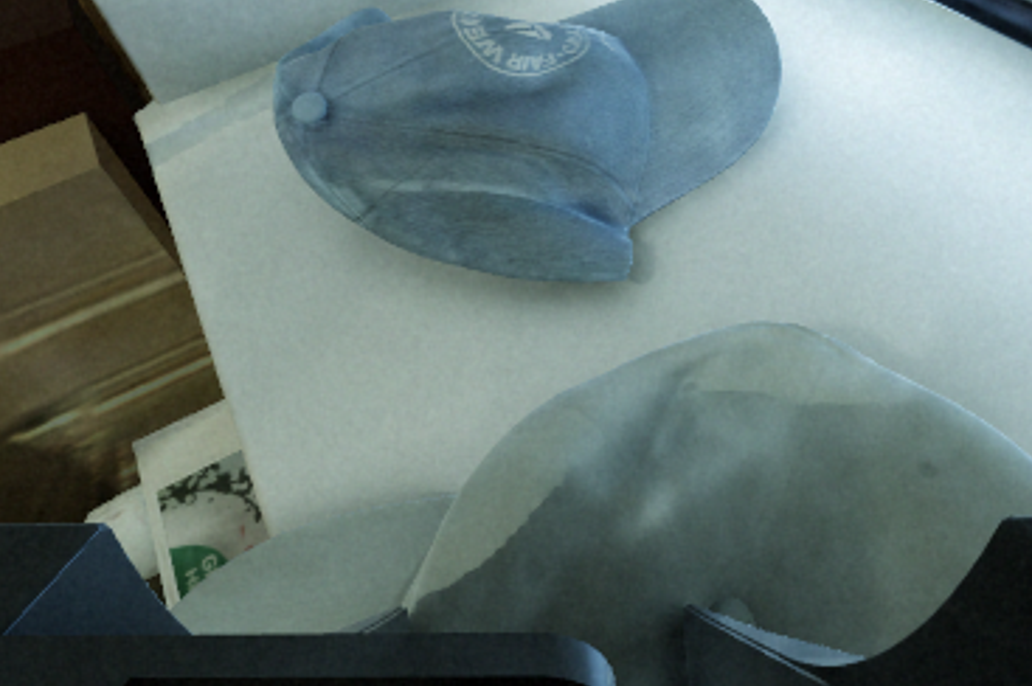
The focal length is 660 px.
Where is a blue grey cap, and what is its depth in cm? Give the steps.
Location: (605, 88)
Endpoints: (292, 161), (770, 118)
Size in pixels = sqrt((770 - 292)^2 + (161 - 118)^2) = 480 px
True size ≈ 22.4 cm
Distance = focal length * true size / size in pixels = 660 * 22.4 / 480 = 30.8 cm
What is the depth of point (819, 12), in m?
0.39
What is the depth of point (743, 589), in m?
0.16
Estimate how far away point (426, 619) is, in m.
0.14
